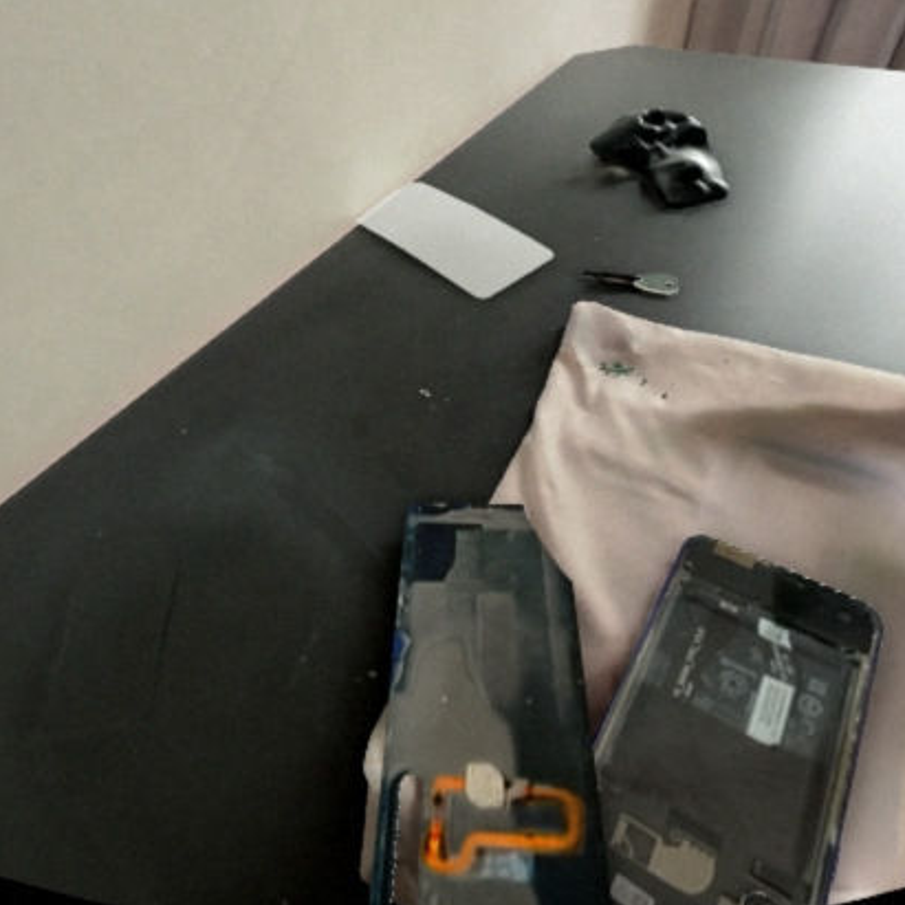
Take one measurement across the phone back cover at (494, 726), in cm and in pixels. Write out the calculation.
Real size ~ 7.0 cm
Opposite edges: (385, 726), (589, 726)
Apparent size = 589 - 385 = 204 px
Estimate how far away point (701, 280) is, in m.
0.35
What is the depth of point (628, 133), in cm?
41.8
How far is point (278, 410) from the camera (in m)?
0.30
